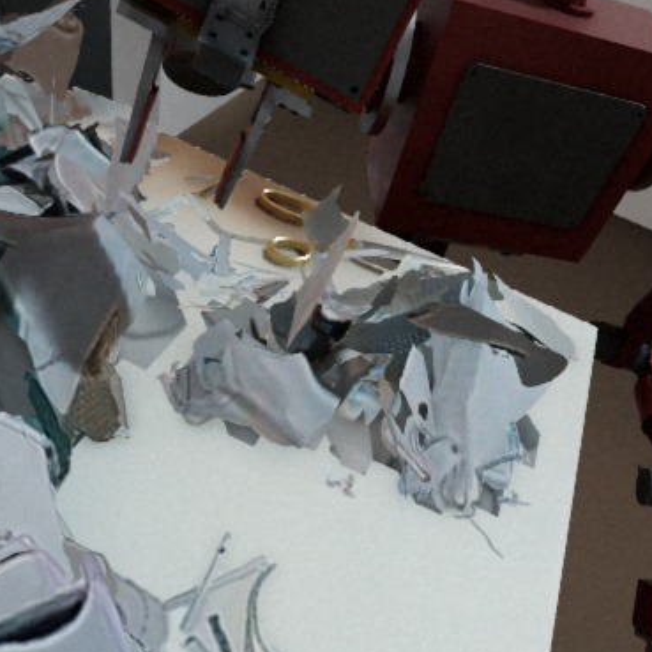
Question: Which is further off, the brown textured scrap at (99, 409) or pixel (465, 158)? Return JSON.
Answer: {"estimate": "pixel (465, 158)"}

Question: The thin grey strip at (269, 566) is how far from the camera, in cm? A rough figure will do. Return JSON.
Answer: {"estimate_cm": 37}

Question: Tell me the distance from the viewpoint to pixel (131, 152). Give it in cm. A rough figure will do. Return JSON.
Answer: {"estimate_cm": 38}

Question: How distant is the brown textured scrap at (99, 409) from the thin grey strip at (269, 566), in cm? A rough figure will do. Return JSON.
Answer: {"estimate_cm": 16}

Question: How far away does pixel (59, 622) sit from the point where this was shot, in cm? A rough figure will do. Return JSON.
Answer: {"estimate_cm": 24}

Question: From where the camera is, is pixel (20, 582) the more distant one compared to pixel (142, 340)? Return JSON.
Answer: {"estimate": false}

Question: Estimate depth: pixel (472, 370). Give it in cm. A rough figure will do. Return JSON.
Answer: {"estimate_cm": 43}

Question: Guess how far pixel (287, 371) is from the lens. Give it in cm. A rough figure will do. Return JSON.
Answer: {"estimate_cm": 44}

